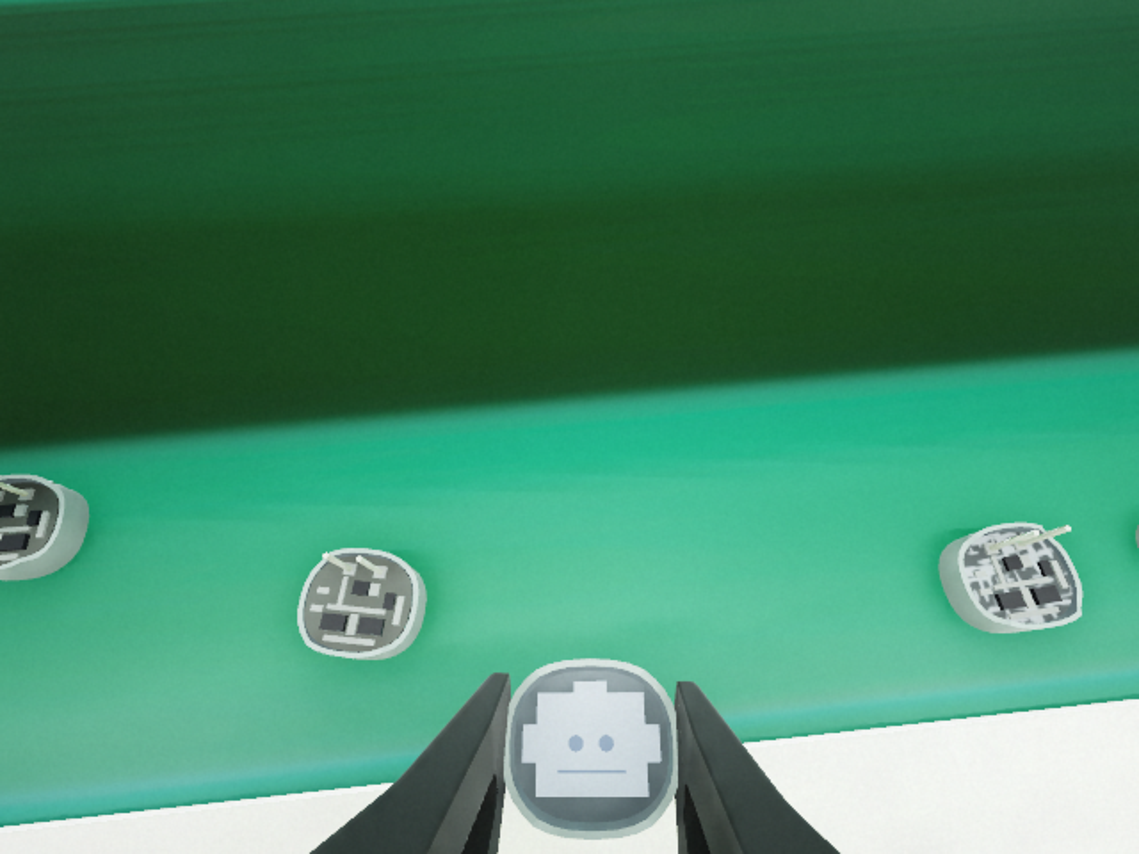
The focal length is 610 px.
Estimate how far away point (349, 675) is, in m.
0.152
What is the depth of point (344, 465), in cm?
17.4
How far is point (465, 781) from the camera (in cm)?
7.1
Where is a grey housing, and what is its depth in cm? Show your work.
Location: (572, 735)
Edge pixels: (505, 749), (675, 749)
Span in the image = 675 - 505 = 170 px
Physical span ≈ 2.8 cm
Depth = focal length · physical span / span in the image = 610 · 2.8 / 170 = 10.0 cm
